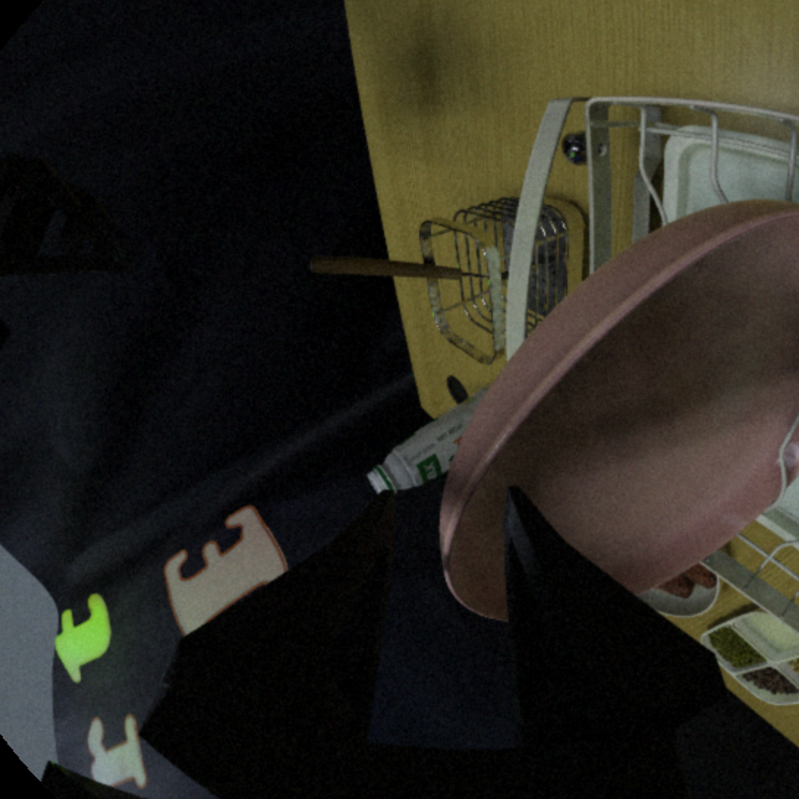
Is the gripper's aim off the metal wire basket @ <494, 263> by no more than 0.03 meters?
No.

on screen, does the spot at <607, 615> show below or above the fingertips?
Below.

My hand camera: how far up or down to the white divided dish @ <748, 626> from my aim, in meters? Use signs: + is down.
+0.264

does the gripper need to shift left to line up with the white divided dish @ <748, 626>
No.

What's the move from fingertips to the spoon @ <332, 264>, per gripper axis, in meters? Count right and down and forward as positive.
[-0.092, -0.037, +0.191]

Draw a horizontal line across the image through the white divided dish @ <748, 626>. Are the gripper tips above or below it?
Above.

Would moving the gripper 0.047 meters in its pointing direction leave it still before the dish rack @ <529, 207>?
Yes.

